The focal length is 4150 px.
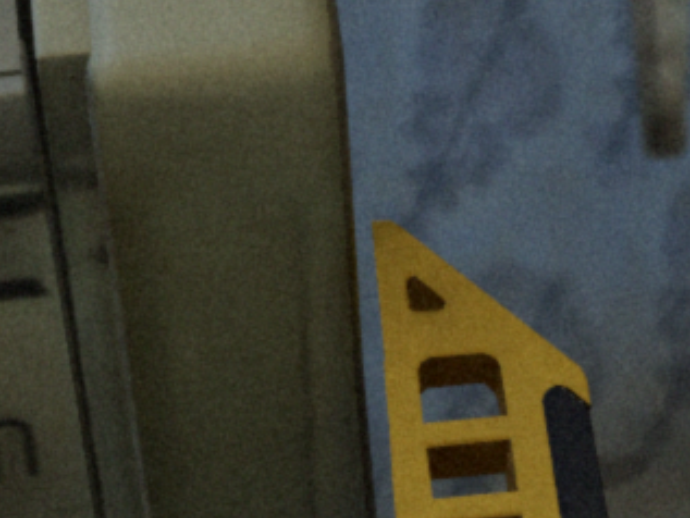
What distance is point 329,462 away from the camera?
0.568 m

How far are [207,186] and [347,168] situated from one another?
1.9 cm

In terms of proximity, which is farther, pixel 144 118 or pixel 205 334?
pixel 205 334

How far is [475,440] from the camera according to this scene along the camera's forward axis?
519mm

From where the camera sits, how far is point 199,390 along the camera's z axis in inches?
21.79

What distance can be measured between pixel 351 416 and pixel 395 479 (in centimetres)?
4.7

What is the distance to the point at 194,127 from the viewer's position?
0.513 meters

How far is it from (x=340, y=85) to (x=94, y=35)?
0.031 metres

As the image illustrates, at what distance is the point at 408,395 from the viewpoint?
0.523m

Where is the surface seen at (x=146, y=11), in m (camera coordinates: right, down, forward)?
(-0.024, -0.030, 0.512)

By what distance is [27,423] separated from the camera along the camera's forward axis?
56.1 centimetres

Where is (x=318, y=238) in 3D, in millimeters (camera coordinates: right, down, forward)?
(-3, -3, 532)

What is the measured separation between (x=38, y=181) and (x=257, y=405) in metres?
0.052

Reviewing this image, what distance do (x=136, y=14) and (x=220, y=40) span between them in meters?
0.012

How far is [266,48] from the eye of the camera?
1.668 ft

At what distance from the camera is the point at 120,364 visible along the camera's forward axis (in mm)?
558

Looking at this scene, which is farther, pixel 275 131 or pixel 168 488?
pixel 168 488

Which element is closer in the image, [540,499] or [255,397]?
[540,499]

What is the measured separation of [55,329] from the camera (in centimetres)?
54.6

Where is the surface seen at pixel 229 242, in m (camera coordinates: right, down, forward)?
(-0.015, -0.002, 0.531)
